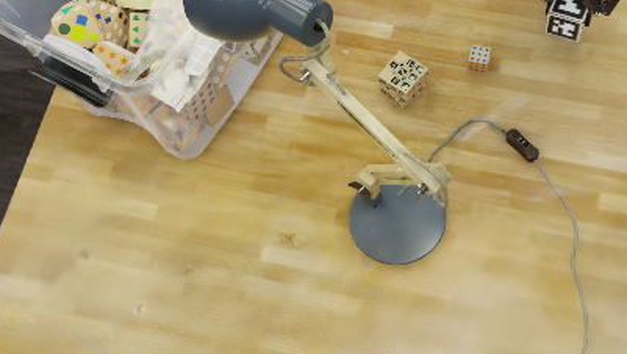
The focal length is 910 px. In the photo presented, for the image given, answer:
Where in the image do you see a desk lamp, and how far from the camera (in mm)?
(225, 2), 1088 mm

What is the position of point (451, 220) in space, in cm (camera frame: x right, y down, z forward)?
(21.0, 6.6, 138.8)

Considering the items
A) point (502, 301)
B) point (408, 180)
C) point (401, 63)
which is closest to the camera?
point (408, 180)

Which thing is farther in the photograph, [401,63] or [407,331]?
[401,63]

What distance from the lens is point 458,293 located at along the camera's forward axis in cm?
134.2

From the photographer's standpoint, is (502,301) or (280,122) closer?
(502,301)

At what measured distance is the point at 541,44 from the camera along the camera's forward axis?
148.5 centimetres

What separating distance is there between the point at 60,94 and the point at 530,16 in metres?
0.796

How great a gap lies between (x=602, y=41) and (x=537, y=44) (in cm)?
10.4

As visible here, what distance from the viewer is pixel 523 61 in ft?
4.845

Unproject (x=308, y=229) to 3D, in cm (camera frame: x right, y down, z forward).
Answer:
(-0.7, 8.1, 141.2)

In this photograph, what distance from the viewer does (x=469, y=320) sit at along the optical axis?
1.324 m

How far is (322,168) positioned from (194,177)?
207 mm

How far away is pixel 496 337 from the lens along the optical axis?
4.295ft

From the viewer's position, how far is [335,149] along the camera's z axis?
57.46 inches

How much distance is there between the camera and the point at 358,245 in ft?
4.545

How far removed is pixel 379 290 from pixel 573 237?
30.0 cm

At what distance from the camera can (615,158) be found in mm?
1392

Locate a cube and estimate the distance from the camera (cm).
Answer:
(399, 75), 143.2 cm
